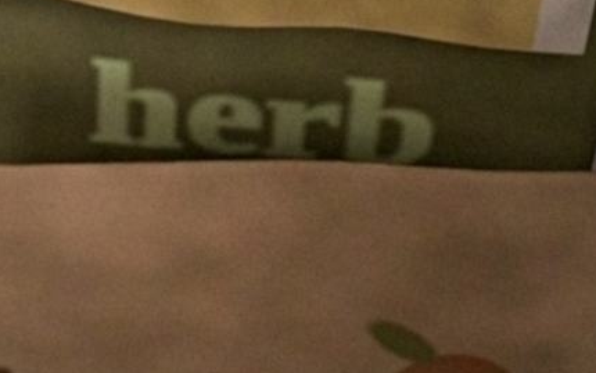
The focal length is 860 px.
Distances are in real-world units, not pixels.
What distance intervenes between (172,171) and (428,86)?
0.034m

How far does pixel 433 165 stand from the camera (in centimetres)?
9.1

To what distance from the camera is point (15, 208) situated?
0.065m

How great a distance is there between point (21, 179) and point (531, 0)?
0.050 meters

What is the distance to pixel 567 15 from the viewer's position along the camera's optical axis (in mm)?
83

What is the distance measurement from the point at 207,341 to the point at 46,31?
37 millimetres

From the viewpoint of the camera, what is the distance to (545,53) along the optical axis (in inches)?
3.47

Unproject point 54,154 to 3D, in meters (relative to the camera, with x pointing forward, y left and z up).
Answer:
(0.090, 0.026, 0.003)

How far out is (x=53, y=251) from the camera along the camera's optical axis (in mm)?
67

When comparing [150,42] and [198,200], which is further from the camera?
[150,42]

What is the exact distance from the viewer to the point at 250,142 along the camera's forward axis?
0.089 m

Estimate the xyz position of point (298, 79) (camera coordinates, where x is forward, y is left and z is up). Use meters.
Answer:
(0.087, 0.000, 0.011)

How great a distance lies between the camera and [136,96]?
8.8 centimetres

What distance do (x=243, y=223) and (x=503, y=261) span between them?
0.070ft

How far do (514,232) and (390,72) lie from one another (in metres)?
0.025

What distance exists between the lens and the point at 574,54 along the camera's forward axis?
0.290 ft

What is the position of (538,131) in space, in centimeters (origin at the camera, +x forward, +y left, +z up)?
(9.1, -2.5, 0.6)

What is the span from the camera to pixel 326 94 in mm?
88

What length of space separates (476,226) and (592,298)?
0.51 inches

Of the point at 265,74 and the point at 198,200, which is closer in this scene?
the point at 198,200
